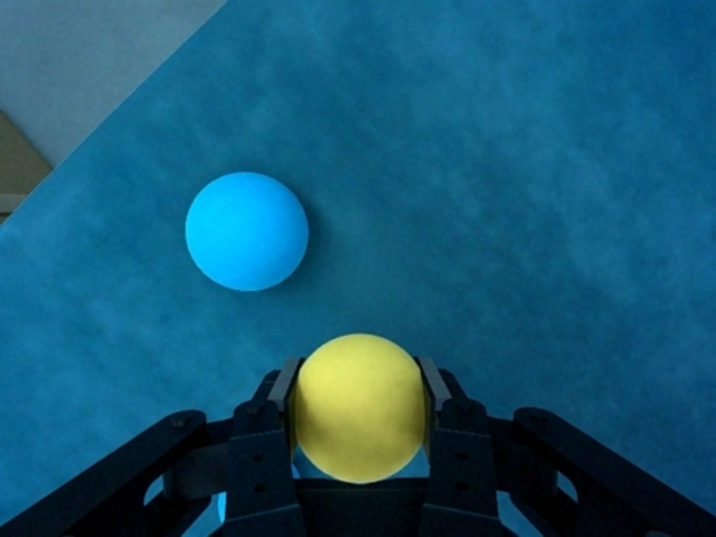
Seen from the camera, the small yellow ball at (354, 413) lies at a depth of 11.4 cm.
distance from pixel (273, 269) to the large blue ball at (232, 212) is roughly 3.4 cm
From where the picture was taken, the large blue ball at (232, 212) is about 17.7 cm away.
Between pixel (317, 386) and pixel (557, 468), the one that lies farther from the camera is pixel (317, 386).
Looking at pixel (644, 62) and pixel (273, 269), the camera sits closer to pixel (273, 269).
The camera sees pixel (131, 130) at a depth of 22.9 cm.
